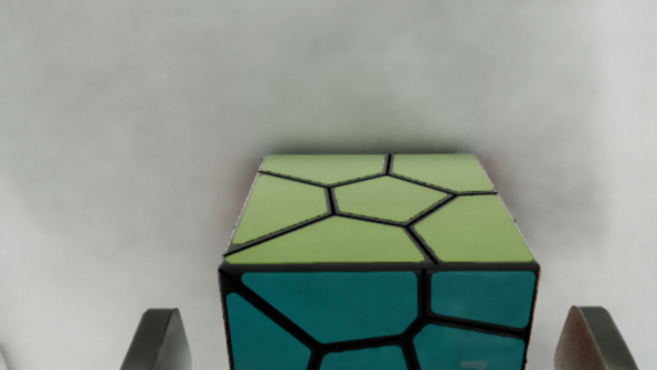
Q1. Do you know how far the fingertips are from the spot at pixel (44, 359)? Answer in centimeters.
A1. 11.7 centimetres

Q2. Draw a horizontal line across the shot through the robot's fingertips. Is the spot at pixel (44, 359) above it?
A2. no

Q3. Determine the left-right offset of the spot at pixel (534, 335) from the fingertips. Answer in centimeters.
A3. right by 5.3 centimetres

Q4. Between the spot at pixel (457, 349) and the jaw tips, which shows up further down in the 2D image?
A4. the spot at pixel (457, 349)

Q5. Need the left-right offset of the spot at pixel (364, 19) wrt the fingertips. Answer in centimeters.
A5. left by 0.2 centimetres

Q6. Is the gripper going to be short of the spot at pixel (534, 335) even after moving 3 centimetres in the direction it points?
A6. no

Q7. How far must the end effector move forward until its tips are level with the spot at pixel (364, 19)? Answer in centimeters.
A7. 3.8 centimetres

